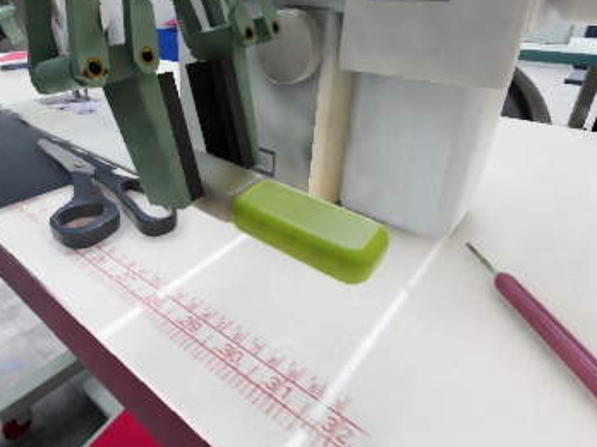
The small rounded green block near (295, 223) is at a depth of 14.5 cm.
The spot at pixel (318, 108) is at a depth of 24.7 cm.
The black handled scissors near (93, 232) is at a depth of 22.7 cm.
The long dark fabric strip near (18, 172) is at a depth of 30.2 cm.
